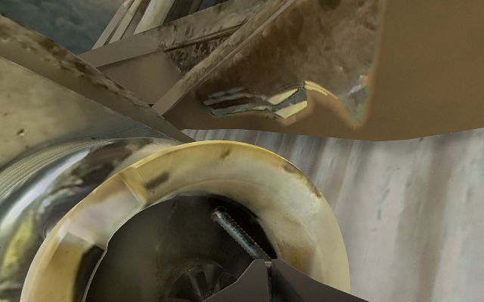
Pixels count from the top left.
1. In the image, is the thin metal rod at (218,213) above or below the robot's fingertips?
The thin metal rod at (218,213) appears above the robot's fingertips in the image.
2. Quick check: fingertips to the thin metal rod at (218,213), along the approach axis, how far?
The thin metal rod at (218,213): 13 millimeters.
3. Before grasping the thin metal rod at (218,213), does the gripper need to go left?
yep
